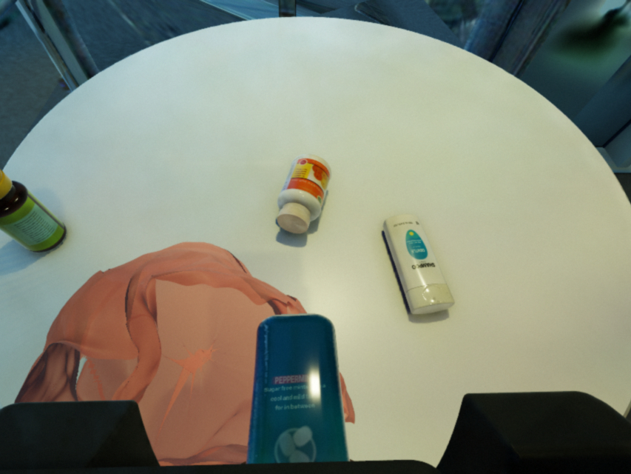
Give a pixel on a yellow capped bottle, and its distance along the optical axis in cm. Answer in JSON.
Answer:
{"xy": [24, 206], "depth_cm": 33.4}

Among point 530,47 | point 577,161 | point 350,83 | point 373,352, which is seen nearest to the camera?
point 373,352

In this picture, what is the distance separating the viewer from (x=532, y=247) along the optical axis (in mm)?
429

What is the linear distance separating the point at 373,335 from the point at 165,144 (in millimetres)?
415

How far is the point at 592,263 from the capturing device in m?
0.42

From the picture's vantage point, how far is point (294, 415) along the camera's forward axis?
128 millimetres

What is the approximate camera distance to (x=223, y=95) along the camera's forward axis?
1.867ft

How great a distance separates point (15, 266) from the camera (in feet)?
1.22

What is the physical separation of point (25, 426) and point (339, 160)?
0.48m

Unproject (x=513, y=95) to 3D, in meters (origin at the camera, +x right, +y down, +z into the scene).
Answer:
(0.356, -0.254, 0.605)

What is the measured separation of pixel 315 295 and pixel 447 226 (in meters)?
0.20

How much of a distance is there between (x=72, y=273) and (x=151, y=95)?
34.8cm

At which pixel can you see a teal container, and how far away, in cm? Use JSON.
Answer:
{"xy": [295, 416], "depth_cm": 12.7}

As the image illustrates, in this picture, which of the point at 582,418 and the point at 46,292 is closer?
the point at 582,418

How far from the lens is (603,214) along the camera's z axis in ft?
1.53

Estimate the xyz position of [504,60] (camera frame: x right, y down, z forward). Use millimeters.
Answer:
(851, -799, 1518)

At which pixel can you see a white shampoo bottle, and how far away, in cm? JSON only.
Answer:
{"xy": [424, 261], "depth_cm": 37.5}

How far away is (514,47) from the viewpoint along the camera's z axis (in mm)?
1450

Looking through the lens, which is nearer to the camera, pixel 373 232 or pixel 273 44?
pixel 373 232

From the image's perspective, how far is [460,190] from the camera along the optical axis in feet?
1.56
